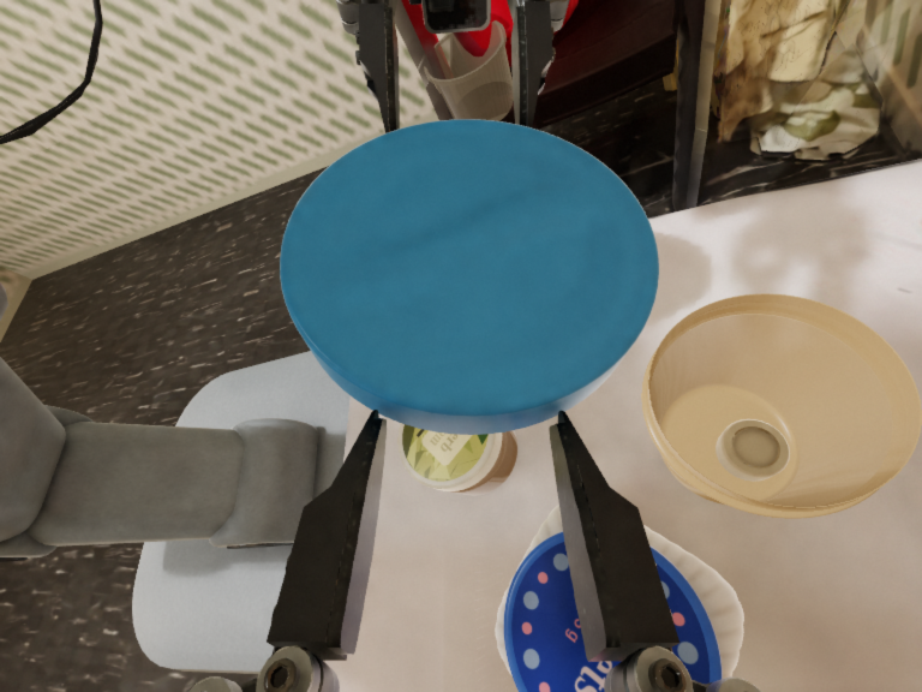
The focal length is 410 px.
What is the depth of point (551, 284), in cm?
13.5
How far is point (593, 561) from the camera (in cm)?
8.8
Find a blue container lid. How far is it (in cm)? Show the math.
Pixel: (429, 286)
Edges: (280, 276), (659, 276)
Size in the image = 659 - 280 = 379 px
Actual size ≈ 12.4 cm
Distance from the camera = focal length × actual size / size in the image = 410 × 12.4 / 379 = 13.4 cm
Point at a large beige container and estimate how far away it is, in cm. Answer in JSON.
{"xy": [784, 355], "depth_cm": 29.9}
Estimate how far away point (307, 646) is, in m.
0.08
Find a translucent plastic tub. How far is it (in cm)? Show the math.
Pixel: (476, 79)
Edges: (428, 80), (510, 69)
Size in the image = √((510 - 428)² + (80 - 69)²) = 83 px
Actual size ≈ 13.5 cm
Distance from the camera = focal length × actual size / size in the image = 410 × 13.5 / 83 = 66.7 cm
